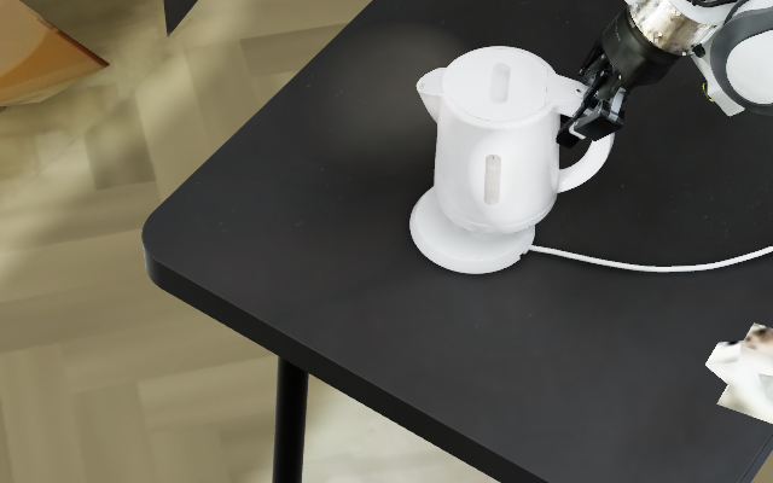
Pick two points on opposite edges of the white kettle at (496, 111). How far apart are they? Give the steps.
Actual span ≈ 19.2 cm
Opposite edges: (466, 53), (548, 212)
Apparent span = sqrt((548 - 466)^2 + (212 - 53)^2) = 179 px
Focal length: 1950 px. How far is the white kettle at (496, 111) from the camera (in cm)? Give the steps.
Distance = focal length * actual span / apparent span = 1950 * 19.2 / 179 = 209.2 cm
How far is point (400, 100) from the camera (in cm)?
226.1
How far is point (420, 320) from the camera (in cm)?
204.7
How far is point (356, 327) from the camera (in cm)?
203.9
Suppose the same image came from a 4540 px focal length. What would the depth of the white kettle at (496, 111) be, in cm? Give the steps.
Distance = focal length * actual span / apparent span = 4540 * 19.2 / 179 = 487.0 cm
